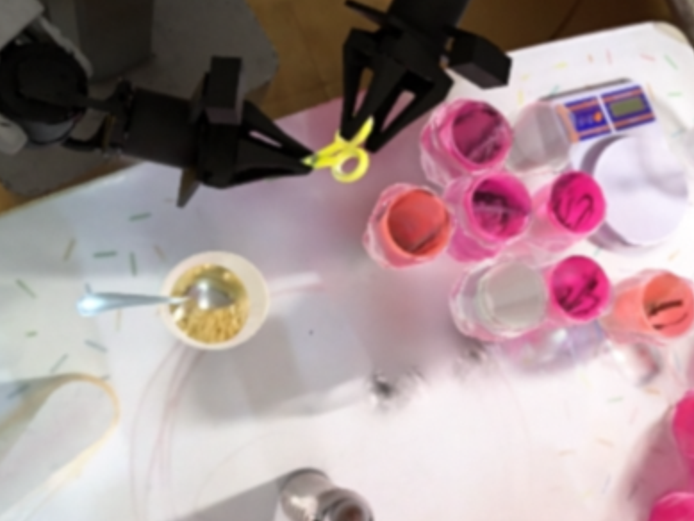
If I'm looking through this camera, how far away is the pink cup at column 553, row 198?
A. 21.9 cm
B. 48.2 cm
C. 105.9 cm
Answer: C
If I'm looking through this camera, how far away is the orange cup at column 409, row 232?
A. 189.4 cm
B. 103.0 cm
C. 348.4 cm
D. 56.0 cm
Answer: B
If I'm looking through this camera, how far away is the yellow scissors at column 347, row 152?
A. 35.9 cm
B. 70.7 cm
C. 99.3 cm
D. 50.4 cm
Answer: B
If I'm looking through this camera, how far away is the spot at column 86, row 116?
A. 142.7 cm
B. 661.2 cm
C. 307.2 cm
Answer: A
If I'm looking through this camera, how far away is the spot at column 598, row 129?
A. 25.1 cm
B. 52.7 cm
C. 11.9 cm
D. 110.8 cm
Answer: D
If I'm looking through this camera, how far away is the spot at column 134, row 36?
A. 312.7 cm
B. 133.7 cm
C. 204.5 cm
Answer: B
Please give distance of the pink cup at column 553, row 198 from the yellow scissors at column 347, row 152.
A. 15.0 cm
B. 43.6 cm
C. 25.6 cm
Answer: B
